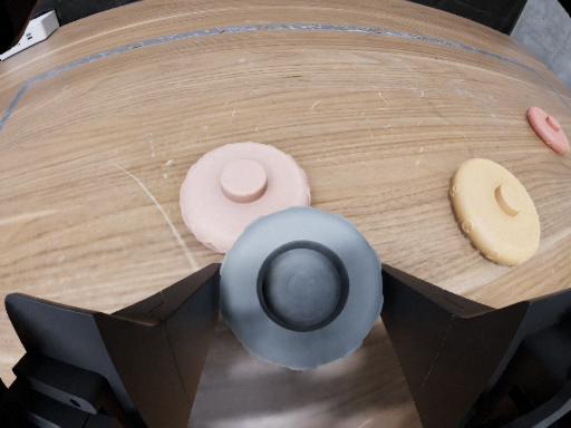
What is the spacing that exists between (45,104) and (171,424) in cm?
34.4

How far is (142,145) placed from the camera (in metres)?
0.19

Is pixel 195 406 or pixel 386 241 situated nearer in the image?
pixel 195 406

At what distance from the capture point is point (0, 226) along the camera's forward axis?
0.14 m

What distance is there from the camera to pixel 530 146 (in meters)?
0.24

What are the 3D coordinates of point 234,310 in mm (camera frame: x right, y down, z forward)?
(-17, 33, 90)

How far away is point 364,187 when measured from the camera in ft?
0.59

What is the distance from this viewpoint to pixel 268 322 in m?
0.09

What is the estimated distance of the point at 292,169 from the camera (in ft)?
0.53

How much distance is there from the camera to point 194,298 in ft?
0.25

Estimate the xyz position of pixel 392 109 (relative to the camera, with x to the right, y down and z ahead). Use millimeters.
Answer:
(98, -96, 232)

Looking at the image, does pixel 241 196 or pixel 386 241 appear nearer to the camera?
pixel 241 196

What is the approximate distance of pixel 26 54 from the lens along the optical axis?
0.31 m

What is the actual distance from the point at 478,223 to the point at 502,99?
28.3 centimetres

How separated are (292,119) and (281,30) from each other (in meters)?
0.19

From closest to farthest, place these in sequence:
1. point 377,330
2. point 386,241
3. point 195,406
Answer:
point 195,406, point 377,330, point 386,241

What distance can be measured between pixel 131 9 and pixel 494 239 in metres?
0.63
